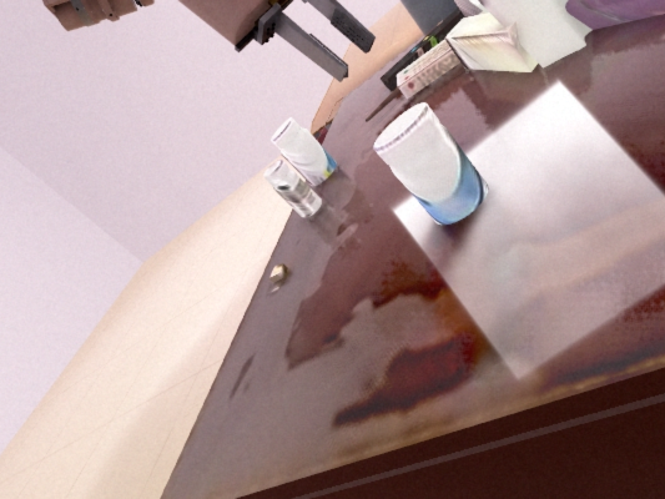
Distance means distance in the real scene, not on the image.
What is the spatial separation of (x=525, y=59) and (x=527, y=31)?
22 mm

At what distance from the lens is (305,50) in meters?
0.518

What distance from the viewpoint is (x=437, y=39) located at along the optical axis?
0.704m

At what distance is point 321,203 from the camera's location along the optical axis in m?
0.574

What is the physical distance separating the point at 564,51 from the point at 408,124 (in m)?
0.187

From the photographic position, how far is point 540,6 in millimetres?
408

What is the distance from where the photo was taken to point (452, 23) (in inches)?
27.49

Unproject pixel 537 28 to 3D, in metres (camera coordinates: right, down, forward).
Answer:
(0.170, -0.185, 0.413)

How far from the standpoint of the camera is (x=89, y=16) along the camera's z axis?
0.765 m

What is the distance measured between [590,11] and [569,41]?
0.026m

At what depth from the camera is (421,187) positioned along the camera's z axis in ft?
1.092

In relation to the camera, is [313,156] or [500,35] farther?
[313,156]

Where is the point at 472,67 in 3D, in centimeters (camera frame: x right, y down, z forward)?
(15.2, -19.8, 54.3)

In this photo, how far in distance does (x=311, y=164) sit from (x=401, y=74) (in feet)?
0.522

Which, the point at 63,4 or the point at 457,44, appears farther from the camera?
the point at 63,4

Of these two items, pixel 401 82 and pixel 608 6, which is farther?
pixel 401 82

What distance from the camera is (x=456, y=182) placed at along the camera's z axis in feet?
1.078

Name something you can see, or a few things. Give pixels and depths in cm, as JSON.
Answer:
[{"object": "large white pill bottle", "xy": [311, 165], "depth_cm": 62.7}, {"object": "white carton", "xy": [493, 40], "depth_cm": 44.9}, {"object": "small white pill bottle", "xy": [305, 197], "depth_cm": 56.0}]
